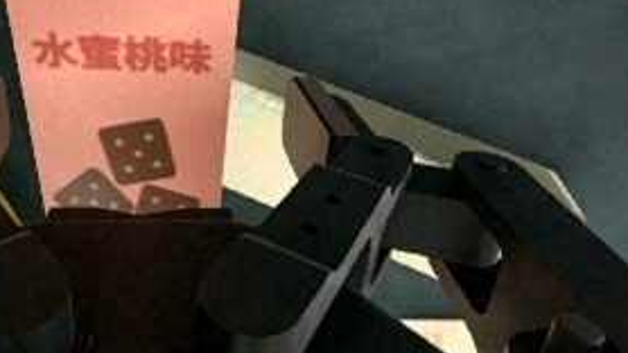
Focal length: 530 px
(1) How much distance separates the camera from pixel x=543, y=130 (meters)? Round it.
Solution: around 0.21 meters
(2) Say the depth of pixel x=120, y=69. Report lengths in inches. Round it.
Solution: around 5 inches
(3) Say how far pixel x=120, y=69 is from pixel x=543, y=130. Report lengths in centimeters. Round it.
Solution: around 15 centimeters
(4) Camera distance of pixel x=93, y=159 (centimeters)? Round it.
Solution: around 13 centimeters
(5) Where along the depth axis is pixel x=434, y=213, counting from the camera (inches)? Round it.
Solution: around 4 inches
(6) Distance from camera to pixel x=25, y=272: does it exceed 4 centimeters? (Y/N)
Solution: Y
